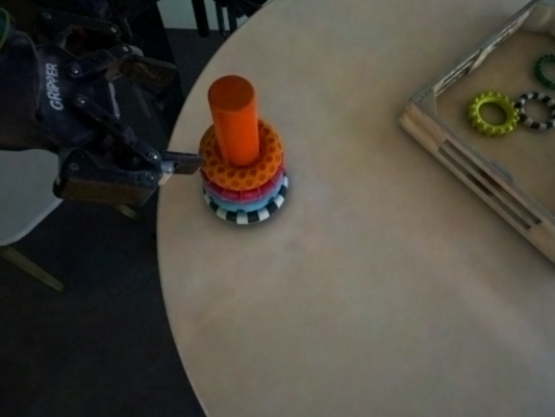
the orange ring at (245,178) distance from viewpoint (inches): 16
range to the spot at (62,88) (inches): 10
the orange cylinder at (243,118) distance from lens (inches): 13
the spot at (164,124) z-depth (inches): 43
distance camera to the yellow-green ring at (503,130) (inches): 21
